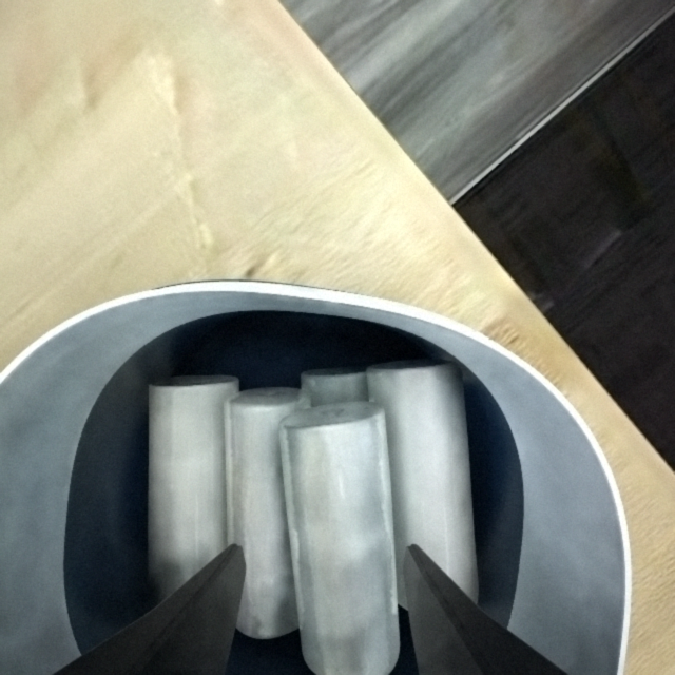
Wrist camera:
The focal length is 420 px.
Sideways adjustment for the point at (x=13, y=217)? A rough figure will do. About 5 inches to the left.
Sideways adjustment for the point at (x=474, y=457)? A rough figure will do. About 2 inches to the right.
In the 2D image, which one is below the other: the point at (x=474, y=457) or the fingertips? In the 2D image, the fingertips are below the point at (x=474, y=457).
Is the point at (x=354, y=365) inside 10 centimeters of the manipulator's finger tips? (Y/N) Y.
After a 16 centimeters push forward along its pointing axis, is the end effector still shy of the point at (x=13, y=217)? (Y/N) N.
